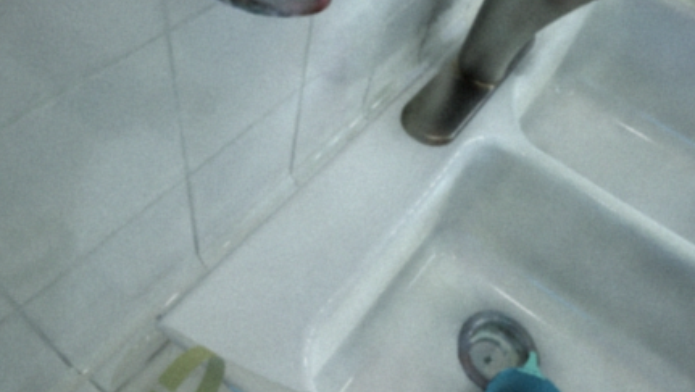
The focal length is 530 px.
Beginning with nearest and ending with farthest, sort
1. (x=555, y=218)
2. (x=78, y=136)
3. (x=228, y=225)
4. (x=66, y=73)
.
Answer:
(x=66, y=73)
(x=78, y=136)
(x=228, y=225)
(x=555, y=218)

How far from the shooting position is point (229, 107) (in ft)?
1.042

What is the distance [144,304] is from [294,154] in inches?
6.59

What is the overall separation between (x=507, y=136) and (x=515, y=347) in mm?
278

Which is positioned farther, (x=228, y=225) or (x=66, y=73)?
(x=228, y=225)

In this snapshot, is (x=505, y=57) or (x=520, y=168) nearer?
(x=505, y=57)

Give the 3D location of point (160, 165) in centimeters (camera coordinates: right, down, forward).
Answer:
(-10.3, -1.7, 29.4)

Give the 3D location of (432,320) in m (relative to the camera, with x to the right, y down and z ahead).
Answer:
(0.106, 0.153, 0.646)

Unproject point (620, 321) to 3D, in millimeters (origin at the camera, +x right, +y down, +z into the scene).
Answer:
(333, 153, 634)

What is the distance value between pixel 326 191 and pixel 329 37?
0.150 m

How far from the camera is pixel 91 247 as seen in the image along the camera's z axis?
0.287 m

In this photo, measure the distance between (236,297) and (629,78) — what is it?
0.764 metres

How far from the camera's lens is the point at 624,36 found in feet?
2.712

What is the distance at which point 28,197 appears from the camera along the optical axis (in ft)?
0.743

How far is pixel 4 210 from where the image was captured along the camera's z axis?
0.721ft

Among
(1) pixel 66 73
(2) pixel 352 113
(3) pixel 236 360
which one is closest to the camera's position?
(1) pixel 66 73

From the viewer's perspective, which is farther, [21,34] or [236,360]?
[236,360]

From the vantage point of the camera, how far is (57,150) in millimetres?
224

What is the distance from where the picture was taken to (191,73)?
0.267 meters

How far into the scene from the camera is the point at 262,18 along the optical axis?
28.9 cm

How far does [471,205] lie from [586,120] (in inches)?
14.78

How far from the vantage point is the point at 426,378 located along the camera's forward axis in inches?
23.80

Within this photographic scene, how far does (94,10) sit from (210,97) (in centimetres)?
10.0
